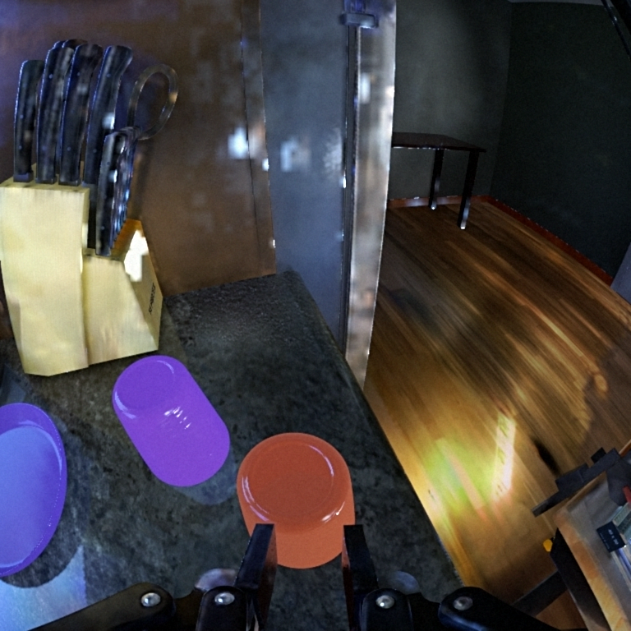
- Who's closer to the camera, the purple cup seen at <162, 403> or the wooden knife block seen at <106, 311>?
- the purple cup
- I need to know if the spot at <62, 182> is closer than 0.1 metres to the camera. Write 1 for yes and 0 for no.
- 0
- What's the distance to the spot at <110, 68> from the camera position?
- about 156 millimetres
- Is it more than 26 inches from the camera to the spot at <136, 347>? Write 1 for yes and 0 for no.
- 0
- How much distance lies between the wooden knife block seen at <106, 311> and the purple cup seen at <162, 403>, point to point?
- about 156 millimetres
